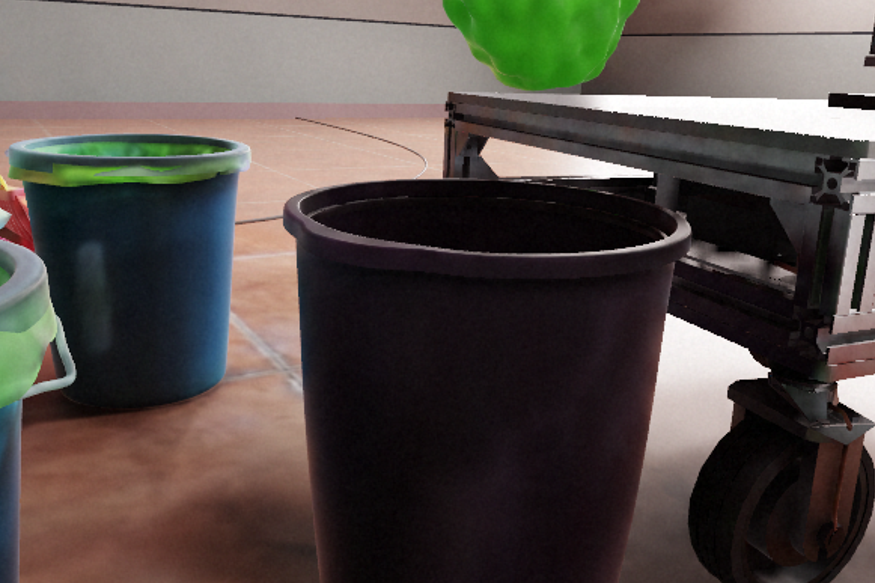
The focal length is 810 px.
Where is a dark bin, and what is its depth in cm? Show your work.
Position in the image: (423, 482)
Edges: (303, 399), (653, 399)
Apparent size = 653 - 303 = 350 px
Real size ≈ 21.0 cm
Depth = focal length × real size / apparent size = 810 × 21.0 / 350 = 48.6 cm
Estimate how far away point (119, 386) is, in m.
0.909
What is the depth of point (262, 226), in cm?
193.1
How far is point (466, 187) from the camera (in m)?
0.637
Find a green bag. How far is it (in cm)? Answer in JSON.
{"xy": [511, 14], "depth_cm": 43.0}
